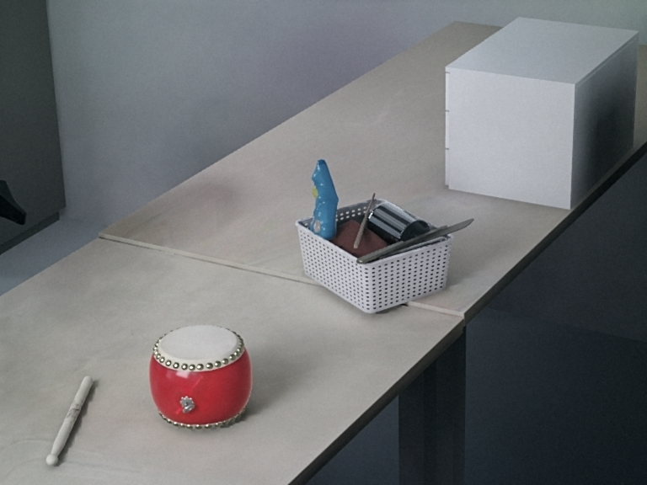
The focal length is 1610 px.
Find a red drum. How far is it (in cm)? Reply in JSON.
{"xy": [189, 381], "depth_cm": 213.9}
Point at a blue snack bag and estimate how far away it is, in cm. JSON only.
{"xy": [323, 213], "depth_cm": 252.5}
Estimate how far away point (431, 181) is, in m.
2.965
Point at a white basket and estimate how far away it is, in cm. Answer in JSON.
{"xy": [302, 222], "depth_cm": 259.2}
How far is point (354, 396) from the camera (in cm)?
225.7
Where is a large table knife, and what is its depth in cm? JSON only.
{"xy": [435, 235], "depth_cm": 251.1}
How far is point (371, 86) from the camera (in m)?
3.478
